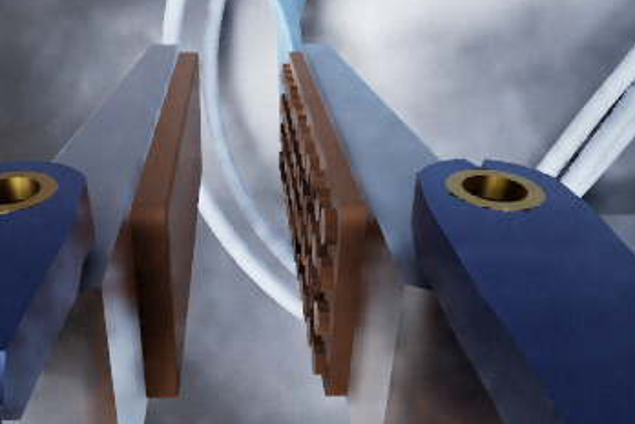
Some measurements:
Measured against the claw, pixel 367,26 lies right.
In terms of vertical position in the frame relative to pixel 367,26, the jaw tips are further down.
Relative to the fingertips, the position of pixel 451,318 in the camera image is lower.
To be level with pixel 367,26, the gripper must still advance 0.119 meters.
